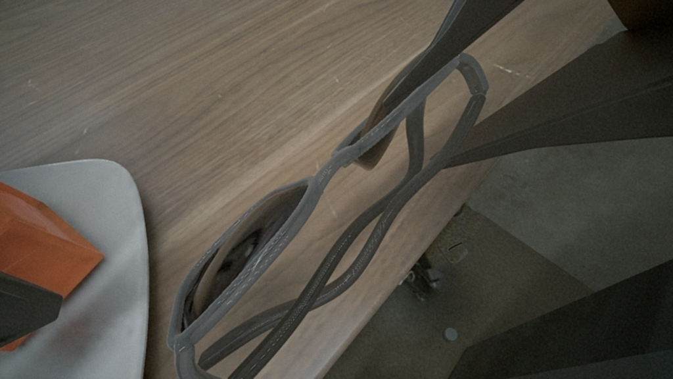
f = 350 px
[request] I'd like the distance from the camera to the spot at [507, 187]. Give it in inches. Round it. Reply in plain English.
[reply] About 43 in from the camera.
[request] What's the distance from my viewpoint to the dark grey sunglasses at [267, 231] (inches)? Round it. Reply in plain English.
[reply] I'd estimate 4 in.
[request] How far back from the lens is the spot at [517, 360] (inches)? Round it. Reply in plain English.
[reply] 24 in from the camera.
[request] The spot at [300, 75] is how far from the dark grey sunglasses at [267, 231] (inches)? Round it. Reply in plain English.
[reply] I get 8 in.
[request] Distance of the spot at [478, 7] from the lens (inches)? Round it. Reply in plain English.
[reply] About 3 in.
[request] Out of the spot at [496, 240] and the spot at [432, 210], which is closer in? Reply in plain English.
[reply] The spot at [432, 210] sits closer.
[request] How far is the spot at [64, 228] from the spot at [478, 7] (inches)? Round it. Reply in plain English.
[reply] About 8 in apart.
[request] The spot at [300, 75] vs the spot at [64, 228], which is nearer the lens? Reply in plain English.
[reply] Closer: the spot at [64, 228]
